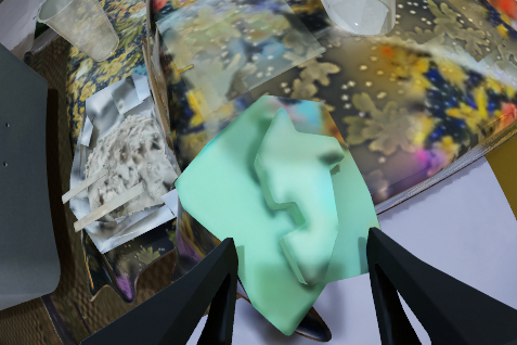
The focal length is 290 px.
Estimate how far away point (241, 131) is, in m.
0.15
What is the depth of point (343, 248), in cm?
13.4
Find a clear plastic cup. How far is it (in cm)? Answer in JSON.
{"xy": [92, 28], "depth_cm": 25.8}
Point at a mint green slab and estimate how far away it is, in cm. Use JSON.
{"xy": [274, 179], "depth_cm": 12.6}
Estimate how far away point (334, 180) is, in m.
0.14
